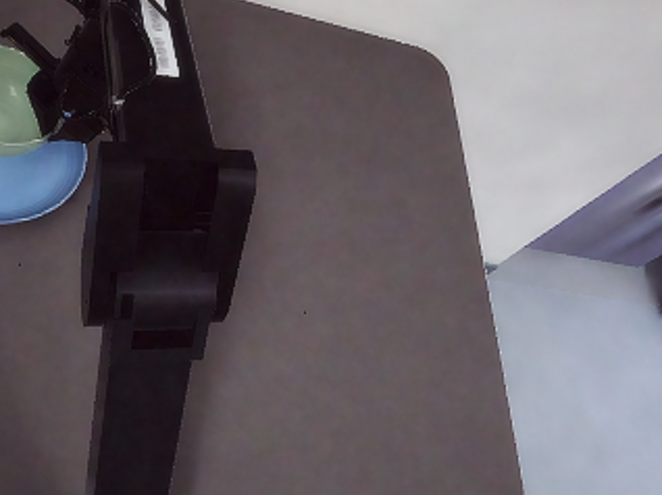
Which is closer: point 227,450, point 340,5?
Looks like point 227,450.
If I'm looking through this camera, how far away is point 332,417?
78.3cm.
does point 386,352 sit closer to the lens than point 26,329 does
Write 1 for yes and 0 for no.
0
